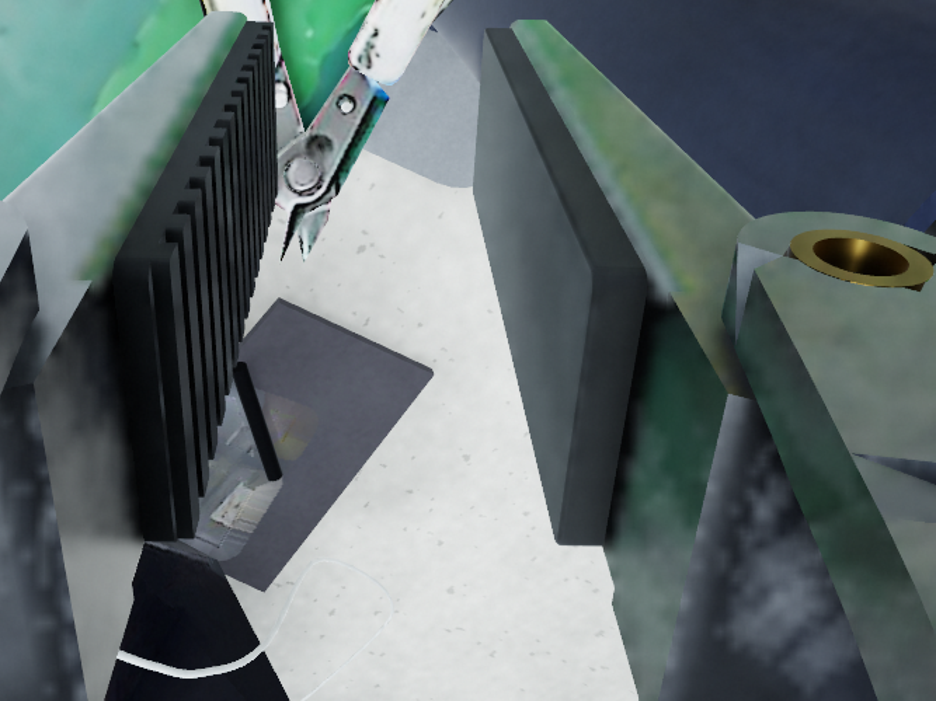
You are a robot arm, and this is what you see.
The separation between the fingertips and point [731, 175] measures 23.0cm.
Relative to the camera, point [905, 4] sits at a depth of 29.5cm.
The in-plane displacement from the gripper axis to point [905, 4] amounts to 16.1cm right and 2.6cm down.
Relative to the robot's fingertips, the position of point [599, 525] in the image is lower.
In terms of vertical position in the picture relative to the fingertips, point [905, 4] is further up.
